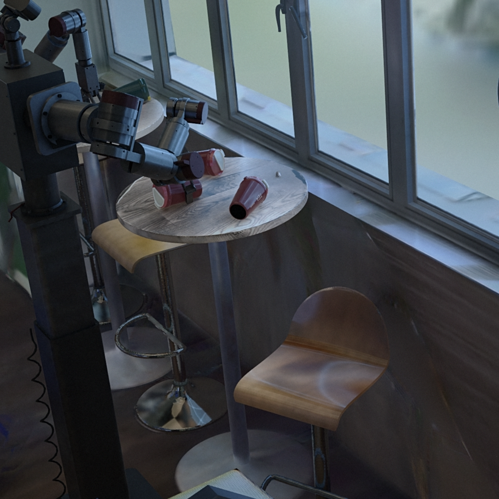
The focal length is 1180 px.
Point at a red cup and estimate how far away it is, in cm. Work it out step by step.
Position in the image: (248, 194)
Edges: (236, 191), (255, 208)
Span in pixels = √((255 − 236)² + (208 − 191)²) = 25 px
True span ≈ 7.7 cm
Distance = focal length × true span ÷ span in pixels = 1180 × 7.7 ÷ 25 = 363.4 cm
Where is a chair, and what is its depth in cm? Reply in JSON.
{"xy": [197, 409], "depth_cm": 443.2}
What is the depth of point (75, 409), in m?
3.57
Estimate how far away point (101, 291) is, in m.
5.24
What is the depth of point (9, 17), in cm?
311.4
